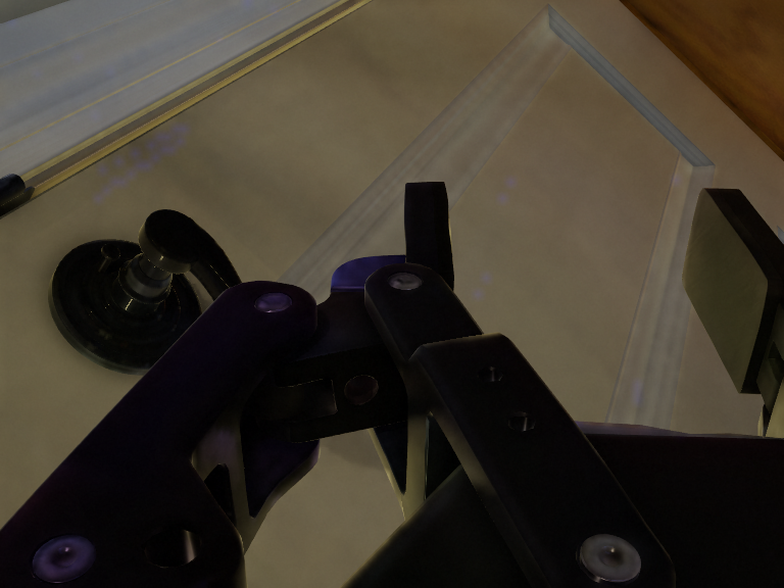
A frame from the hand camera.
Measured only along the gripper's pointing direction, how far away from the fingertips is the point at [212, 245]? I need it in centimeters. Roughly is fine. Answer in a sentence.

The forward distance from the fingertips along the gripper's pointing direction to the point at [212, 245] is 15 cm.

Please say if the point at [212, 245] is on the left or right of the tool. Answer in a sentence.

Aligning the TCP with the point at [212, 245] requires a shift to the left.

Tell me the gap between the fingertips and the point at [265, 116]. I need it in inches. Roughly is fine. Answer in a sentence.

Distance from the claw tips to the point at [265, 116] is estimated at 14 in.

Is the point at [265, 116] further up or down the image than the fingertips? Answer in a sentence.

The point at [265, 116] is further up in the image.

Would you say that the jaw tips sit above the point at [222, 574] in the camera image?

Yes.

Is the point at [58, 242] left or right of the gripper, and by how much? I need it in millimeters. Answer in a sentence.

Laterally, the point at [58, 242] lies away from the gripper tips by 182 mm to the left.

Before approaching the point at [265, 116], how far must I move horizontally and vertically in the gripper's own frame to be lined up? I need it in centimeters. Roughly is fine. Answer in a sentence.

Aligning the claw with the point at [265, 116] in the gripper frame takes 12 cm to the left and 9 cm down.

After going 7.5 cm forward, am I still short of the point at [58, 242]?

yes

